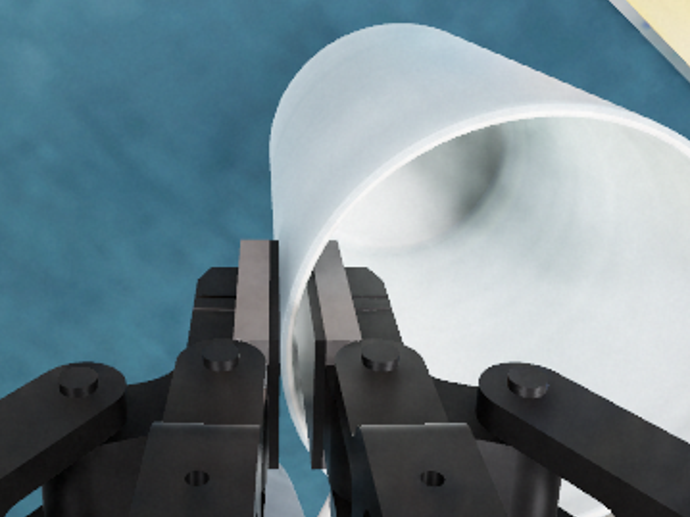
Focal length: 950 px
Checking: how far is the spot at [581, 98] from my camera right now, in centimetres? 14.7 cm.
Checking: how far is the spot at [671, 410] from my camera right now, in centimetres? 17.8 cm.
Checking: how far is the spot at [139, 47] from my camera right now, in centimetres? 28.7 cm.
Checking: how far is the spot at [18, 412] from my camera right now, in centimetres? 11.4 cm.
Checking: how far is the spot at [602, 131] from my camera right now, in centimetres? 18.6 cm.
